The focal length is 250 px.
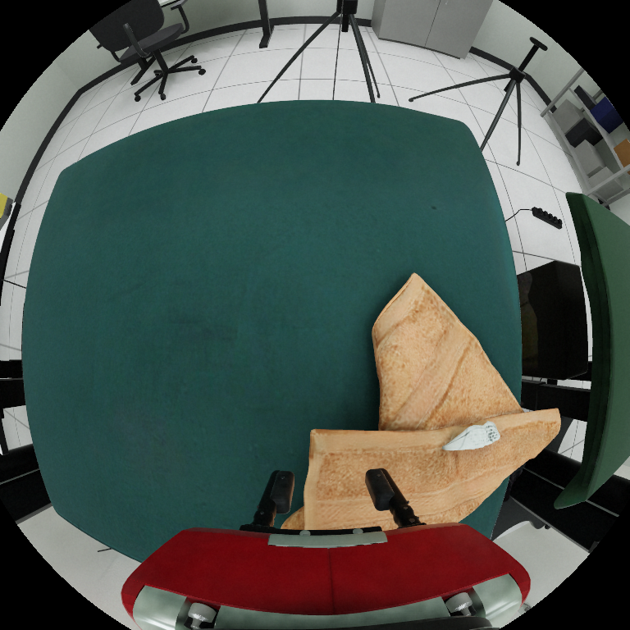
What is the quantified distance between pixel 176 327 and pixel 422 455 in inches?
9.86

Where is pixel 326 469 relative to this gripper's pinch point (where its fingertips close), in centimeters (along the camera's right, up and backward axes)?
(0.5, -1.8, -3.0)

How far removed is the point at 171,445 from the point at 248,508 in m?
0.105

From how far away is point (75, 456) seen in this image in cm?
20.1

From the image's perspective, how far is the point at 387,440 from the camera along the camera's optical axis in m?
0.168

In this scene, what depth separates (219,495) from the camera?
0.203 metres

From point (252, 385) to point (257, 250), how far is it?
0.417 feet

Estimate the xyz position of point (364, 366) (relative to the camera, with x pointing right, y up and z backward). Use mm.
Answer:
(45, -46, -220)

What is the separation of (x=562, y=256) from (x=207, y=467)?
6.298ft

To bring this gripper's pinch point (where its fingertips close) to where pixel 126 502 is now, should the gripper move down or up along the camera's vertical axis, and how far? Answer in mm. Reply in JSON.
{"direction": "down", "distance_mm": 152}

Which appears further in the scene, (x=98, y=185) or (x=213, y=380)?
(x=98, y=185)

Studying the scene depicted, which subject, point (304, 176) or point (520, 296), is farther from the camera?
point (520, 296)

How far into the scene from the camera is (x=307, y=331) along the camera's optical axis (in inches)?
8.78

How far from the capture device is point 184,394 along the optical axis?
216 mm

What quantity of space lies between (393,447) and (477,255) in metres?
0.216

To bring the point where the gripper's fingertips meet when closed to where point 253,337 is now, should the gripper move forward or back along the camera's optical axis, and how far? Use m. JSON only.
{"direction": "forward", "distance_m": 0.095}

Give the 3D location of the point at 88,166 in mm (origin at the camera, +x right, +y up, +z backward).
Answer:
(-396, 260, -253)

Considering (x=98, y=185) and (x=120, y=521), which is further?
(x=98, y=185)

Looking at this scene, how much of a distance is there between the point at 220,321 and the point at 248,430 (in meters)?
0.106

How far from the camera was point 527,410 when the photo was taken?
903mm

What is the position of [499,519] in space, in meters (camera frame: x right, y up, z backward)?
(0.913, -1.010, -0.696)

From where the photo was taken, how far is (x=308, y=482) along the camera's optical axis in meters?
0.150

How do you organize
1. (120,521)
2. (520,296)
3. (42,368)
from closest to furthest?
(120,521) < (42,368) < (520,296)

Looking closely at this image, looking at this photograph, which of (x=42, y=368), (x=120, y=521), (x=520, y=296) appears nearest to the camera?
(x=120, y=521)

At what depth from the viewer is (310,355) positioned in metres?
0.221

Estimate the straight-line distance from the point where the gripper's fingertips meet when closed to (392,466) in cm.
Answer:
7.1

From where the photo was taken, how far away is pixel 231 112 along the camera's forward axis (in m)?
0.256
